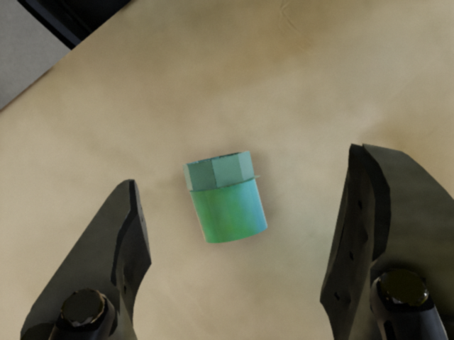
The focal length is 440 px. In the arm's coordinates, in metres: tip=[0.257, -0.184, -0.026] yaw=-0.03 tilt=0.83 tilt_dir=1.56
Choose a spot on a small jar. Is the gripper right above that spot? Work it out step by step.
Small jar: at (233, 217)
Spot straight below the gripper: (240, 193)
Offset right in the image ~ -0.004 m
Offset up in the image ~ -0.009 m
Image right, in the arm's axes = (cos(yaw), sin(yaw)) = (cos(-0.03), sin(-0.03)) = (1.000, -0.030)
Image up, in the arm's axes = (-sin(yaw), cos(yaw)) = (0.030, 1.000)
Move = offset right * image right + offset up * image up = -0.004 * (1.000, -0.030) + (-0.009) * (0.030, 1.000) = (-0.004, -0.009) m
Target = tip + move = (0.257, -0.184) + (-0.004, -0.009) = (0.253, -0.193) m
Distance to move = sqrt((-0.004)**2 + (-0.009)**2) = 0.010 m
Lined up (within 0.02 m)? 0.010 < 0.02, so yes
